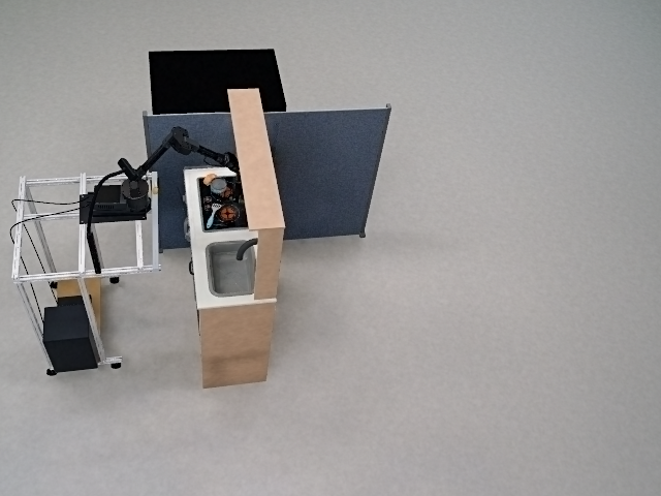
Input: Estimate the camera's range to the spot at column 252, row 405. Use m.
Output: The depth is 3.03 m.
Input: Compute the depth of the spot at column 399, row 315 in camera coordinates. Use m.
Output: 3.39 m.
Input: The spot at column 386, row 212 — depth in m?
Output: 3.77 m from the camera.
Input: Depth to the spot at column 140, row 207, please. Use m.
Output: It's roughly 2.60 m from the lens.
